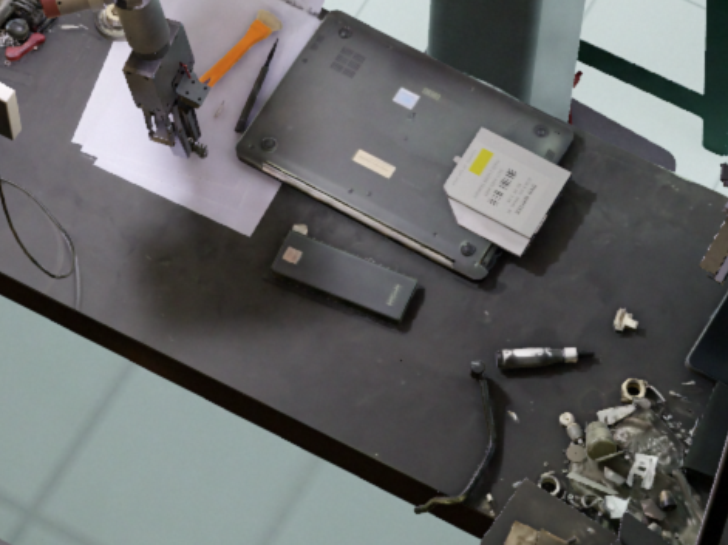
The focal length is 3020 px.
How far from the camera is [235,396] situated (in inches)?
141.54

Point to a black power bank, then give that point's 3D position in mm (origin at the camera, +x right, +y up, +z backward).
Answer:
(359, 286), at (-6, -16, -3586)

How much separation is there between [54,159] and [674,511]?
2.838 ft

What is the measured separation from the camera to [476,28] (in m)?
3.90

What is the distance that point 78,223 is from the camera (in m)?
3.64

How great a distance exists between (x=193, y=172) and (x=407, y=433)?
0.43 metres

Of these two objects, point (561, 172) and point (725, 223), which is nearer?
point (725, 223)

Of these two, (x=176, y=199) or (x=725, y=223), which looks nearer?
(x=725, y=223)

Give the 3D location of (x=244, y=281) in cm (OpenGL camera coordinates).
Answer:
(-14.2, -1.1, -360.6)

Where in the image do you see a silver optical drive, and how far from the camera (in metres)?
[493,209], 3.615 metres

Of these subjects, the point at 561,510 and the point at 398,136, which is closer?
the point at 561,510

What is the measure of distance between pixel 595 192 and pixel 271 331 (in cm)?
43.4

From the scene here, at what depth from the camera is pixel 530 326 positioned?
358.4 cm

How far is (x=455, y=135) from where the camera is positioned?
3670 mm

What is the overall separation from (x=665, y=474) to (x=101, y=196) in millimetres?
758

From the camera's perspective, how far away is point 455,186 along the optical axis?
3628 mm

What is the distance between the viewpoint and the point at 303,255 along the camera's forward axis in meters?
3.60

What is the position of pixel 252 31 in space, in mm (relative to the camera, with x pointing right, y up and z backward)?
(-138, 299, -3752)

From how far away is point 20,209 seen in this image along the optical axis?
364.5 centimetres
